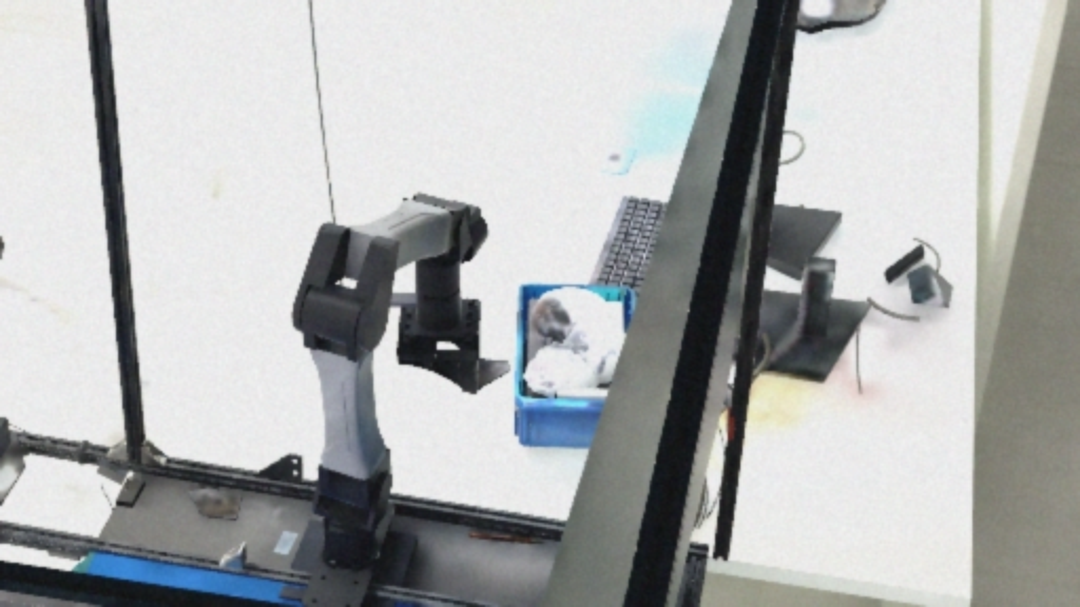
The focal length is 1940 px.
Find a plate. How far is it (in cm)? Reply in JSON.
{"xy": [220, 500], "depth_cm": 249.4}
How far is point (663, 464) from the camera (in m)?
1.007
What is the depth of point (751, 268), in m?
2.156
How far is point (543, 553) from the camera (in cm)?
244.3
